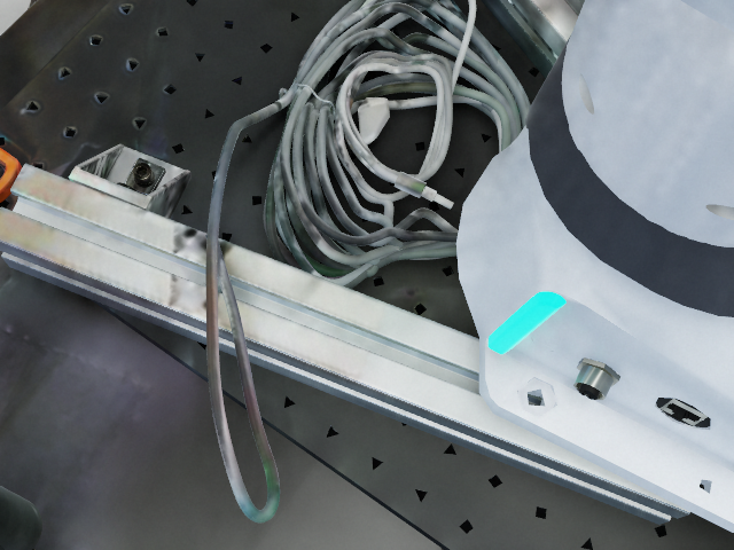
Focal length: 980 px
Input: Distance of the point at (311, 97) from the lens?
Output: The camera is 0.518 m from the point at (311, 97).
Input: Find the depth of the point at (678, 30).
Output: Somewhere near 0.245 m.
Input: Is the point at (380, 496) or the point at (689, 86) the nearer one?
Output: The closer one is the point at (689, 86).
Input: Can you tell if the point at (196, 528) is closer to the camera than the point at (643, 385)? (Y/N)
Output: N
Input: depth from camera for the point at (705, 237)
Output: The point at (705, 237) sits about 0.304 m away.
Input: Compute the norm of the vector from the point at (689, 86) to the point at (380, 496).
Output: approx 0.262 m
